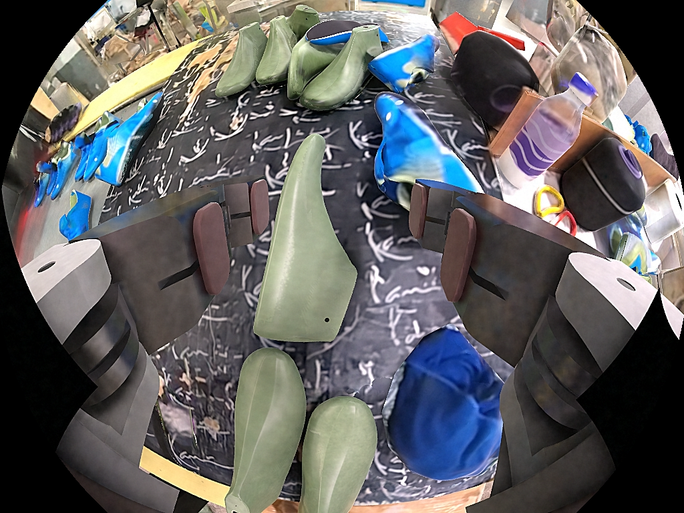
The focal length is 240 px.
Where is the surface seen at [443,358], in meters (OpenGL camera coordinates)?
(0.113, -0.113, -0.233)

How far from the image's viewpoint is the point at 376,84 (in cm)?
37.0

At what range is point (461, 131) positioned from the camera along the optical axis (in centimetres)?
33.5

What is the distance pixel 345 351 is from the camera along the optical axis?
10.38 inches

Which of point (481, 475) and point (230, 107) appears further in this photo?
point (230, 107)

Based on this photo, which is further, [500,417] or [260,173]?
[260,173]

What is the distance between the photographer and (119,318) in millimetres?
32

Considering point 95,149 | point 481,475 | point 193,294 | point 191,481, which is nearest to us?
point 193,294

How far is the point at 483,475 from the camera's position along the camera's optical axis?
20.1 cm

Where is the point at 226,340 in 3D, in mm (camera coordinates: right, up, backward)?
(-150, -109, -271)

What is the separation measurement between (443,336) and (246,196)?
247 millimetres

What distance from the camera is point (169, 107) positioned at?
40.6 cm

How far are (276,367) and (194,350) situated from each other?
14.1 cm

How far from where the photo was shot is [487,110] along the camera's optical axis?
314 mm

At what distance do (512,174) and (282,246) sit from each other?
0.358 metres

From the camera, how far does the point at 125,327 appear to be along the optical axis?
0.115 ft

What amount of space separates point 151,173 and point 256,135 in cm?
23.9

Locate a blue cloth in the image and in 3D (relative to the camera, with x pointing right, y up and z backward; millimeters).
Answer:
[439,400], at (104, -154, -209)
